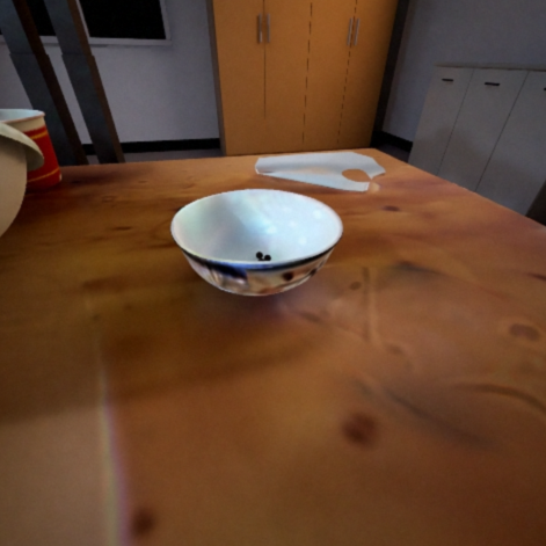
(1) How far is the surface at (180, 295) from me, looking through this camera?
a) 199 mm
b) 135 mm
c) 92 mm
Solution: a
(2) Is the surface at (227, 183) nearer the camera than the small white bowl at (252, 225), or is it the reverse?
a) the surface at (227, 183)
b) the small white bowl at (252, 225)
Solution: b
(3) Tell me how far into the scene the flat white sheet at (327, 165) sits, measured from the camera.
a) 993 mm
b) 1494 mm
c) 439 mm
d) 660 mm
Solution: c
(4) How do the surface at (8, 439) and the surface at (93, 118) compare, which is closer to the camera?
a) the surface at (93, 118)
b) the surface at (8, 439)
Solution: b
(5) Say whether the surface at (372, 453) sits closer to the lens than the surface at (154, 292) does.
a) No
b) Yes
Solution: b
